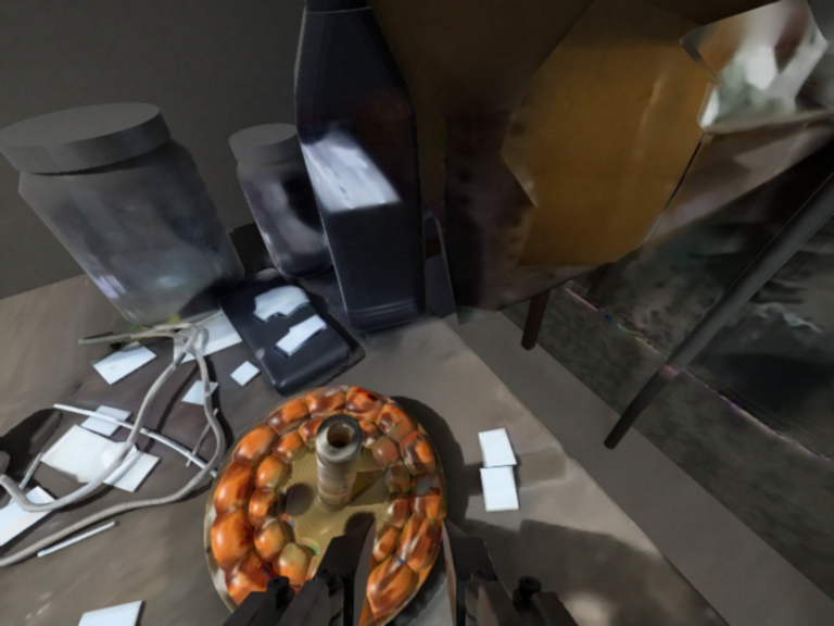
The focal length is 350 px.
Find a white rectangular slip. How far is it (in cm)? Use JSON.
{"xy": [119, 365], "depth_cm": 31.2}
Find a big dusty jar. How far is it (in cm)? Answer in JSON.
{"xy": [190, 259], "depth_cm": 30.6}
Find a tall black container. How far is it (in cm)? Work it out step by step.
Position in the image: (374, 171)
Endpoints: (348, 5), (371, 329)
Apparent span = √((371 − 348)² + (329 − 5)²) = 325 px
Real span ≈ 21.7 cm
Depth = focal length × real span / apparent span = 350 × 21.7 / 325 = 23.4 cm
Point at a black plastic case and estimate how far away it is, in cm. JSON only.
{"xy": [235, 305], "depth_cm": 33.5}
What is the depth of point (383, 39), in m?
0.191
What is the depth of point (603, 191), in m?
0.380
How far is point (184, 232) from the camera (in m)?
0.294
